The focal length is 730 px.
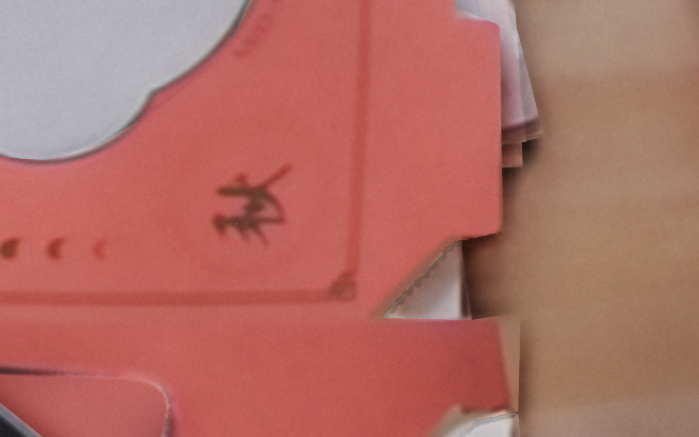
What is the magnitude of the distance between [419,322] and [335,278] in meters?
0.039

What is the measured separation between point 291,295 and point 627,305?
0.138 meters

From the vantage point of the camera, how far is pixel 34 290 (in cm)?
32.3

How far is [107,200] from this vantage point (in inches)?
13.05

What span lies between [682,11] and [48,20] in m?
0.305

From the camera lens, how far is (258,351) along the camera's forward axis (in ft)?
0.972

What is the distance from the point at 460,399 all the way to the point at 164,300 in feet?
0.413

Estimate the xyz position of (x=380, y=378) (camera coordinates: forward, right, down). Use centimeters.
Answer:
(28.5, 1.2, 6.3)

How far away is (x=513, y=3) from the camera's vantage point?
1.162 feet

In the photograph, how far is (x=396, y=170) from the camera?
0.315 metres

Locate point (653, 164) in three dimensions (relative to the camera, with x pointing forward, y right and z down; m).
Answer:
(0.317, 0.137, -0.025)

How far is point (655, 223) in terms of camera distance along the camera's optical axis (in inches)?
11.95

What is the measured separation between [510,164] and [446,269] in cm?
5.7

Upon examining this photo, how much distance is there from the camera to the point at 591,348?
0.927ft

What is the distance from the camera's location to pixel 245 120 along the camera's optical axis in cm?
33.2

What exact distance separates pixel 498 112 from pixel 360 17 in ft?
0.248

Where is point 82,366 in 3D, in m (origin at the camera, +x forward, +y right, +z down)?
(0.306, -0.103, 0.059)

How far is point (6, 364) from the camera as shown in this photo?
1.022 feet
